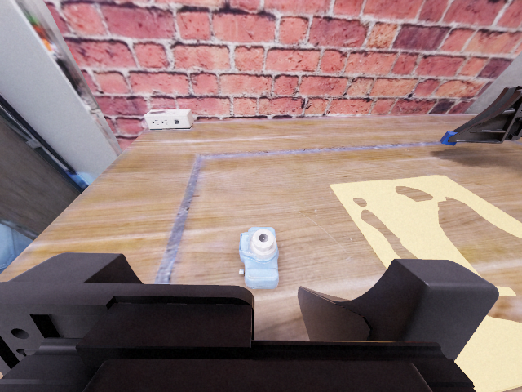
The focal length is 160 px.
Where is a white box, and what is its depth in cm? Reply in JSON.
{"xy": [170, 115], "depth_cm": 53.0}
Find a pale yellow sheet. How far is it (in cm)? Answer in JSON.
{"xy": [401, 212], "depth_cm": 30.2}
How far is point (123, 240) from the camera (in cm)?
25.2
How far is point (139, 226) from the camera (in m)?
0.27
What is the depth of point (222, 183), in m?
0.36
